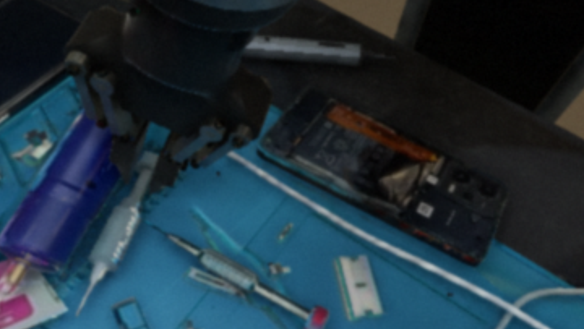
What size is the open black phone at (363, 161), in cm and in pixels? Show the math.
Real size ≈ 16.5 cm
Endpoints: (277, 119), (496, 228)
Apparent size = √((496 - 277)² + (228 - 119)²) = 245 px
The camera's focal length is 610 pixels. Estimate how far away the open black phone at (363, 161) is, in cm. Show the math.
Depth = focal length × real size / apparent size = 610 × 16.5 / 245 = 41.1 cm
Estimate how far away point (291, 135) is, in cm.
42.0
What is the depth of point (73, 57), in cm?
25.9
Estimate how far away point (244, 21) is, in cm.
20.1
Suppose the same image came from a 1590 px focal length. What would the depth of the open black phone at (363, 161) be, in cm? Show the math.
Depth = focal length × real size / apparent size = 1590 × 16.5 / 245 = 107.1 cm
